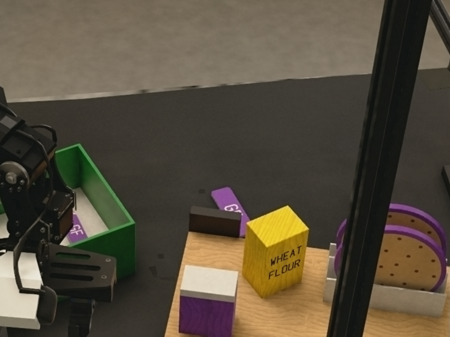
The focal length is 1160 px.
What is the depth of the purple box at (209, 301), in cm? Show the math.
Actual size ≈ 5.4 cm
Edge pixels: (179, 298), (235, 305)
Apparent size = √((235 − 179)² + (305 − 298)²) = 56 px
Depth = focal length × actual size / apparent size = 1160 × 5.4 / 56 = 111.9 cm
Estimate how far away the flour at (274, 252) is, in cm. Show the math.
Actual size ≈ 9.0 cm
Edge pixels: (271, 294), (279, 209)
Apparent size = √((279 − 271)² + (294 − 209)²) = 85 px
Depth = focal length × actual size / apparent size = 1160 × 9.0 / 85 = 122.8 cm
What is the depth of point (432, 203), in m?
1.479
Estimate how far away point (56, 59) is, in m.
2.819
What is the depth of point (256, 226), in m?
1.147
